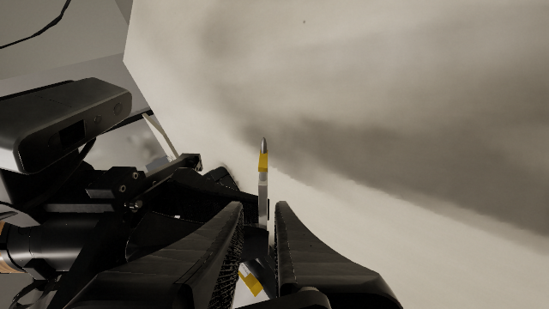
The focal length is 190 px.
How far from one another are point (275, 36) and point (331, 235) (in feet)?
0.546

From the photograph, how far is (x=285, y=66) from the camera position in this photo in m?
0.116

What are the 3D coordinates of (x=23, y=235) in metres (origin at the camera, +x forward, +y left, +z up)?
(0.106, 0.138, -0.045)

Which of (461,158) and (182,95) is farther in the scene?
(182,95)

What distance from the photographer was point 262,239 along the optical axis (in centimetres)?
11.8

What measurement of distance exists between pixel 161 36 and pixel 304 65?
245 millimetres

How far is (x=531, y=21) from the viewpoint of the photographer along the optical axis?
0.156ft

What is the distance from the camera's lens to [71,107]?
98 mm

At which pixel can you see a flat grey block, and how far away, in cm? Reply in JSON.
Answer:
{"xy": [261, 196], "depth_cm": 10.8}

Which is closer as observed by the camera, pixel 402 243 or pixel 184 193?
pixel 402 243

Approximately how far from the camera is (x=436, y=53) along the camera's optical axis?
6.3 cm

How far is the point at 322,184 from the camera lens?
5.85 inches

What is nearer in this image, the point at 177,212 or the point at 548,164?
the point at 548,164

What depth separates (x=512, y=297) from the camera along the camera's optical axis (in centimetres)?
8.4

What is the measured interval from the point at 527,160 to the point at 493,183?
0.040 ft

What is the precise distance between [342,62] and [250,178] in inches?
8.23

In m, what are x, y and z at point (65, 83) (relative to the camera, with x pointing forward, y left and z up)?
(0.113, 0.122, 0.041)

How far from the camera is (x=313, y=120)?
0.397ft
